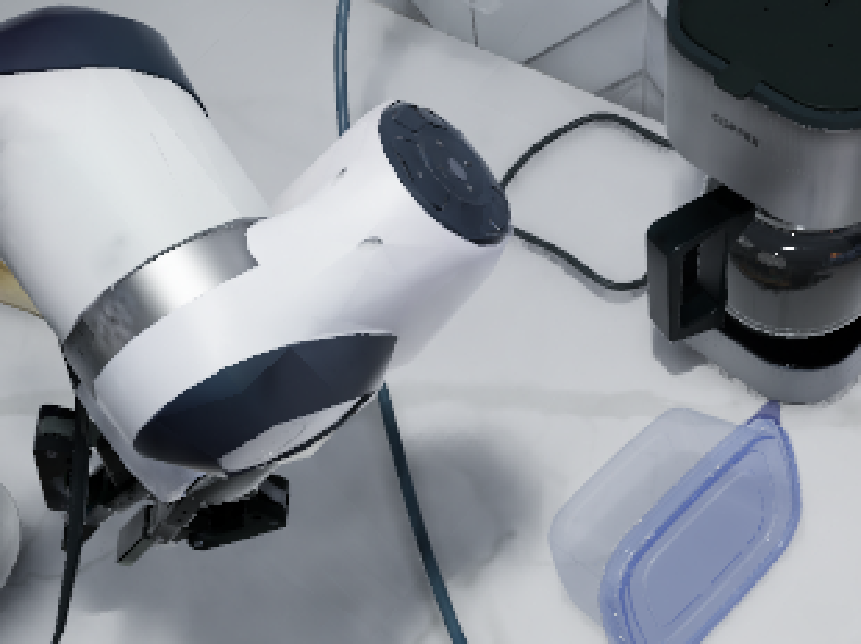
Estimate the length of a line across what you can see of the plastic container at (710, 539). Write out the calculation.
Actual size ≈ 15.8 cm
Edges: (608, 642), (796, 454)
Apparent size = √((796 − 608)² + (642 − 454)²) = 266 px
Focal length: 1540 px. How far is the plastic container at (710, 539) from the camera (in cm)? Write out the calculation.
Distance from the camera = focal length × actual size ÷ apparent size = 1540 × 15.8 ÷ 266 = 91.5 cm
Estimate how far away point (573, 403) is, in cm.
100.1
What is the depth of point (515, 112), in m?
1.142
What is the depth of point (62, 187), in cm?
54.2
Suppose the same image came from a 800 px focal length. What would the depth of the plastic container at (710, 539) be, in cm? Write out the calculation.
Distance from the camera = focal length × actual size ÷ apparent size = 800 × 15.8 ÷ 266 = 47.5 cm
